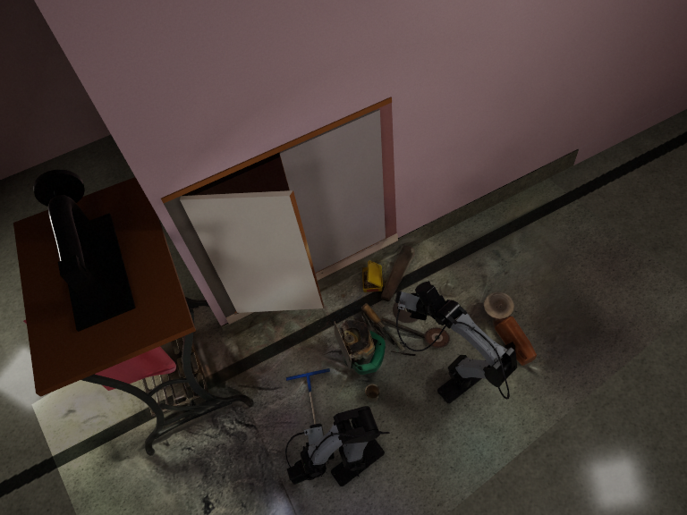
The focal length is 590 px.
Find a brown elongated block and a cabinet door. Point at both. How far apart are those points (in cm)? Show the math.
Brown elongated block: pixel (407, 254), depth ≈ 255.5 cm
Cabinet door: pixel (353, 215), depth ≈ 225.4 cm
Gap across the image ≈ 28.2 cm
Depth gap = 255.5 - 225.4 = 30.1 cm
Distance = √(gap across the image² + depth gap²) = √(28.2² + 30.1²) = 41.2 cm
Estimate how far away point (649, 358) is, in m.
2.244
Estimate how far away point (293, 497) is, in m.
2.084
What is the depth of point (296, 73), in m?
1.658
